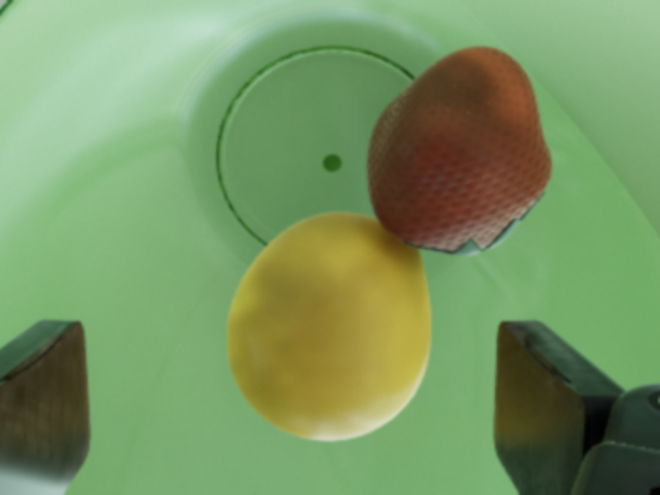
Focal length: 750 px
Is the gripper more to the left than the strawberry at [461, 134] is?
yes

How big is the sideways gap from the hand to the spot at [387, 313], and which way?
right: 2.1 cm

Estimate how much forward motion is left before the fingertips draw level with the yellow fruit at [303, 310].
about 5.3 cm

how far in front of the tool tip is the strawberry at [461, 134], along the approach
about 4.4 cm

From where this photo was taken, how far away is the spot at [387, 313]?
about 17.7 cm

